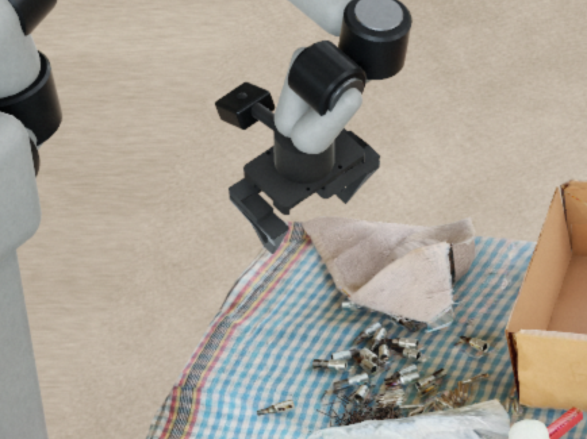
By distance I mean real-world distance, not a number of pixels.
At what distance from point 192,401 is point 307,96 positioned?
348mm

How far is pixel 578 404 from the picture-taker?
140.06 inches

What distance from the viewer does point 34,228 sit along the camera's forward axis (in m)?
3.492

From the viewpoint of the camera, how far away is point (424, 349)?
12.081 feet

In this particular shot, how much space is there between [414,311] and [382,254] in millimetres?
119

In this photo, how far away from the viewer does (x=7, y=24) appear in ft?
11.312

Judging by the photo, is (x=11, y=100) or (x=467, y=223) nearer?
(x=11, y=100)

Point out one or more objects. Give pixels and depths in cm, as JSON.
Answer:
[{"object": "beige towel", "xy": [376, 266], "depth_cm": 379.6}]

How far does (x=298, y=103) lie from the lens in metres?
3.515

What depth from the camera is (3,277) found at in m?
3.519

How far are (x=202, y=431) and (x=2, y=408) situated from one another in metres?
0.193

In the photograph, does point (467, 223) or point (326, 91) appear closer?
point (326, 91)

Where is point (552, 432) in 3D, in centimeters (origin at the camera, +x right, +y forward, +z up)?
(23.9, 349.4, -19.7)

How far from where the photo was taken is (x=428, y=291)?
369.9cm

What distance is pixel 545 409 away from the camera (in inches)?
140.67

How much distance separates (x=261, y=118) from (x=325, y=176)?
0.278 feet

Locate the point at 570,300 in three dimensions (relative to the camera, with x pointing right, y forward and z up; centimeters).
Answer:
(27.2, 372.0, -8.0)
